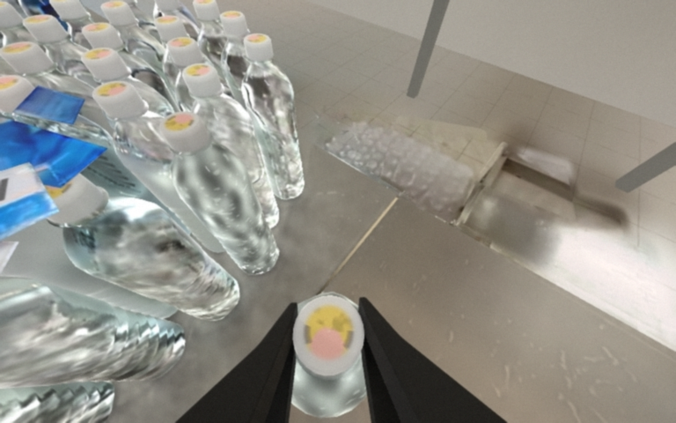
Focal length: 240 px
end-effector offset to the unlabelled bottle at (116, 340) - left by 7.1 inches, then down by 3.7 inches, then forward by 2.7 inches
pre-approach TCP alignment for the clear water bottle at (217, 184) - left by 3.5 inches, then up by 1.2 inches
